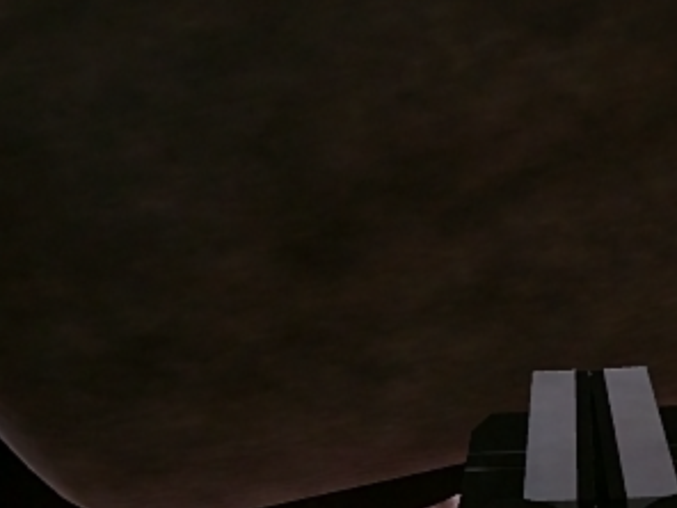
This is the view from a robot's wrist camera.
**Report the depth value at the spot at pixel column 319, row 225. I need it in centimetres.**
17.5 centimetres

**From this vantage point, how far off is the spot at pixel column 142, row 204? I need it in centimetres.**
16.8 centimetres

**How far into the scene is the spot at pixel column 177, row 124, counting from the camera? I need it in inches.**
6.3 inches

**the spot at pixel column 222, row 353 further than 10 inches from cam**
No

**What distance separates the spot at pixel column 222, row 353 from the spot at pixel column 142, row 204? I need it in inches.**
1.3 inches

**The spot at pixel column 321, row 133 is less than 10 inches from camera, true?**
Yes

